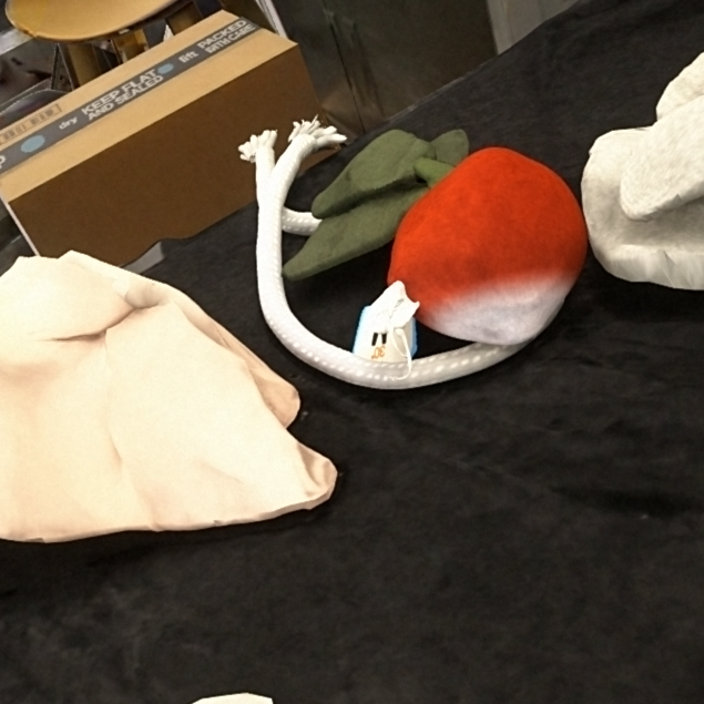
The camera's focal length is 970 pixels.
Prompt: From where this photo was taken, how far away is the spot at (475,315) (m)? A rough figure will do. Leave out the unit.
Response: 0.40

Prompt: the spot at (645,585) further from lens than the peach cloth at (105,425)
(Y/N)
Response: N

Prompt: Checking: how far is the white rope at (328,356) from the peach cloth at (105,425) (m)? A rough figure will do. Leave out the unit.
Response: 0.11

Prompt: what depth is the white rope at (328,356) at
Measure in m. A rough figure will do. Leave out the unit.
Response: 0.45

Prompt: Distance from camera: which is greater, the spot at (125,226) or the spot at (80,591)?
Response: spot at (125,226)

